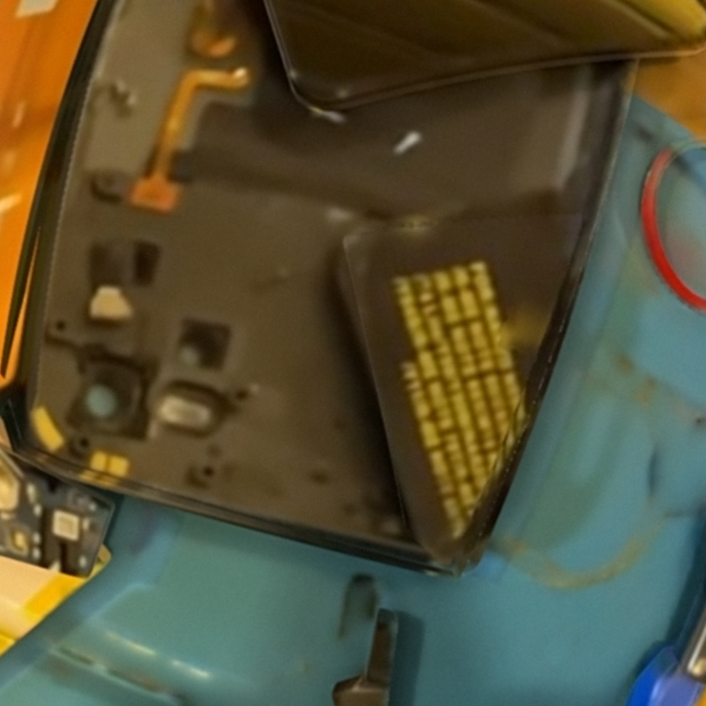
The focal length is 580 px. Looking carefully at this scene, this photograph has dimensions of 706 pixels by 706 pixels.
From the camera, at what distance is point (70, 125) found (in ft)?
0.25

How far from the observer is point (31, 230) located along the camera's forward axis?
0.08 metres

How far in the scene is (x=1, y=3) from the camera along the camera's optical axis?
0.243ft

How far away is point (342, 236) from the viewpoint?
81mm

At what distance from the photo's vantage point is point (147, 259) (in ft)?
0.26

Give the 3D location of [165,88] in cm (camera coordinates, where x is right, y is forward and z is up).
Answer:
(-2.6, 7.7, 4.0)

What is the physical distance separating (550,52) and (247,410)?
0.07m

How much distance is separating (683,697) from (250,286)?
11.3cm

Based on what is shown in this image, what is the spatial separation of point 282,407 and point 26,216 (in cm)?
5.0

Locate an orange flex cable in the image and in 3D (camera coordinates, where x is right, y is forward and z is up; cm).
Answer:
(16,116), at (-5.1, 7.6, 4.0)

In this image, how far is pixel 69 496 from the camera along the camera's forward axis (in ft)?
0.27

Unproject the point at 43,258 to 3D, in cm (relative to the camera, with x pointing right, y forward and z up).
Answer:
(-4.6, 7.9, 1.6)

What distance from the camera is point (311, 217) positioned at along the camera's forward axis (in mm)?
81

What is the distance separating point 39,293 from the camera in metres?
0.08

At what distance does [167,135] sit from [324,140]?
0.88 inches
